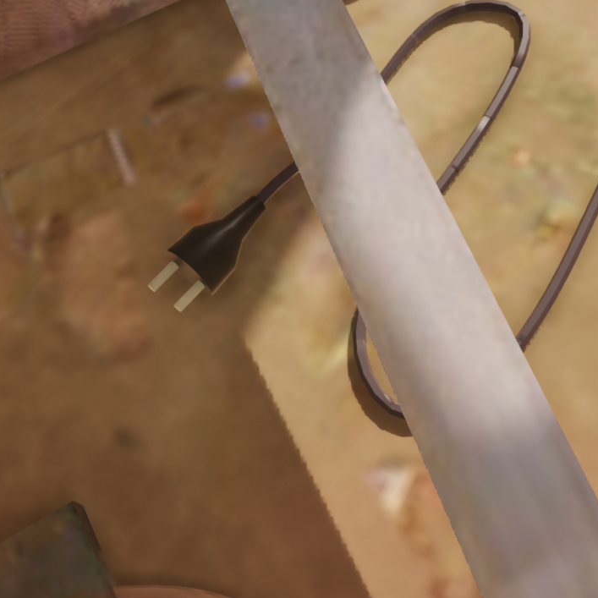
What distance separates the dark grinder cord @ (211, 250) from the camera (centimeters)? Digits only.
39.9
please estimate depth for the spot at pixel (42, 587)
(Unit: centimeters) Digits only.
35.8
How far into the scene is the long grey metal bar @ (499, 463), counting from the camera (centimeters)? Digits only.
28.8
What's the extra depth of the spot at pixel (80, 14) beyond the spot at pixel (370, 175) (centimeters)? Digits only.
15.8
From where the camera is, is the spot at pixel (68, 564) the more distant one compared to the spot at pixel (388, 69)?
no
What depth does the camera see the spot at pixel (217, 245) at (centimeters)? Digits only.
40.0
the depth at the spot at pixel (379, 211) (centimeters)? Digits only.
33.2
